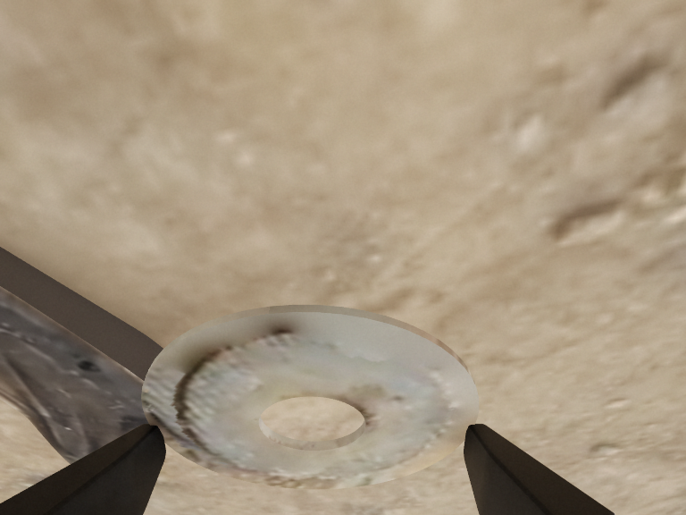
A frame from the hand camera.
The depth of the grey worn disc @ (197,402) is 9 centimetres.
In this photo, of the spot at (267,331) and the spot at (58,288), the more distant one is the spot at (58,288).
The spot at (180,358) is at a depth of 8 centimetres.
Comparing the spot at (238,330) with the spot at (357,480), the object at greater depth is the spot at (357,480).
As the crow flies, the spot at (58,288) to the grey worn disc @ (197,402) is 7 centimetres.
